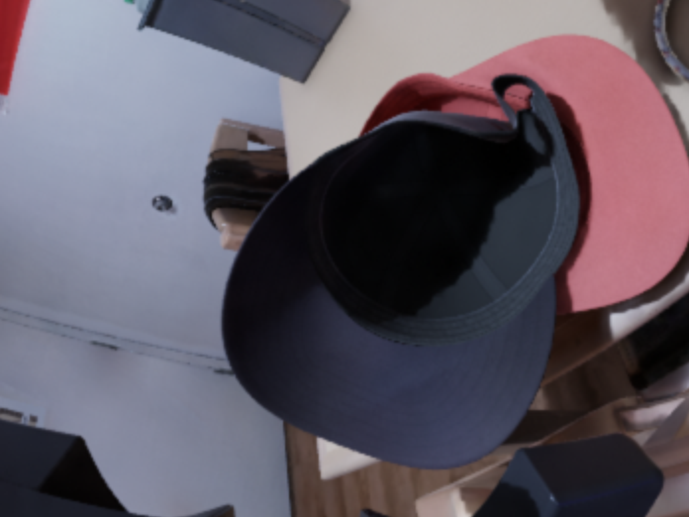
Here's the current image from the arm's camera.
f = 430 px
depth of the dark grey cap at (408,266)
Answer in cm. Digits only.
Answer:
30.9
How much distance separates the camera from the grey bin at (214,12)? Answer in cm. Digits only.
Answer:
67.9
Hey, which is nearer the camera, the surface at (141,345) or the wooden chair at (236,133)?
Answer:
wooden chair at (236,133)
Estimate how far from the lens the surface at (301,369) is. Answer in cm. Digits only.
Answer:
23.3
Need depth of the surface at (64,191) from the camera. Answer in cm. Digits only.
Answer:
114.1
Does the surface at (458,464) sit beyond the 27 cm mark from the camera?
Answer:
No
